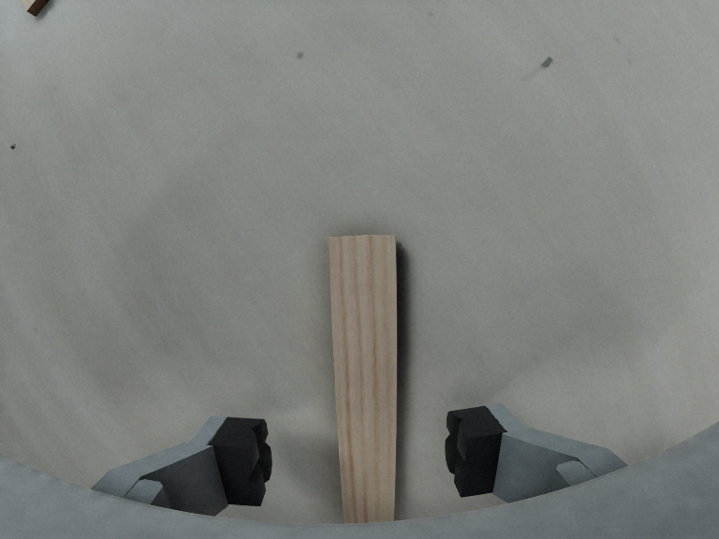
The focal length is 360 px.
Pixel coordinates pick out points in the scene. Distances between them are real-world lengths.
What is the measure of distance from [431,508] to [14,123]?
231 millimetres

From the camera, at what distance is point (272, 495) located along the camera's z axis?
108 millimetres

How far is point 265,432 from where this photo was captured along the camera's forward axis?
8.3 cm

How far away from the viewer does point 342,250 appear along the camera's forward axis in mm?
92

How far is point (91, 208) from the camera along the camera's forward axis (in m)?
0.096

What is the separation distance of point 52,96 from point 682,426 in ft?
1.030

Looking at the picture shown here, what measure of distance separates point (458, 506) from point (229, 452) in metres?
0.093

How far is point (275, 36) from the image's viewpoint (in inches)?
3.63

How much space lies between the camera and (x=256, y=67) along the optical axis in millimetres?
93

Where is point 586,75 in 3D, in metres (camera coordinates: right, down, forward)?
(0.080, -0.068, 0.094)

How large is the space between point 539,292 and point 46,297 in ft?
0.580

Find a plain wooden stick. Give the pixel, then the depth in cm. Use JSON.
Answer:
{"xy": [373, 436], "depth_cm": 9.8}

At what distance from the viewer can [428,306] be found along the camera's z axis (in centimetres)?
10.2

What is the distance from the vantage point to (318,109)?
9.5 centimetres

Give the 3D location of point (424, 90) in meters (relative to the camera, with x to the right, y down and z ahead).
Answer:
(0.019, -0.053, 0.095)
